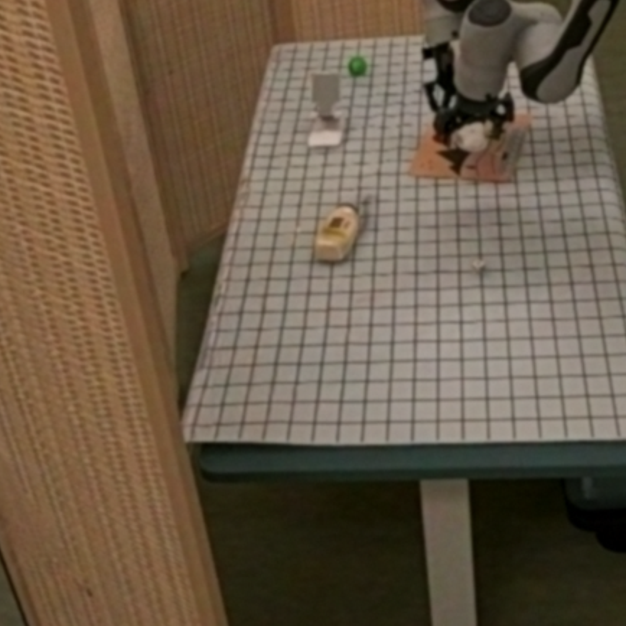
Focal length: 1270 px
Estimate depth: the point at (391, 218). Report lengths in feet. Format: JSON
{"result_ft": 7.8}
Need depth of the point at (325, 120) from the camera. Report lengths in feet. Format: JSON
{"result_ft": 8.8}
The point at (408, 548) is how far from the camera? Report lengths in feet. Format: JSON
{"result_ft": 8.9}
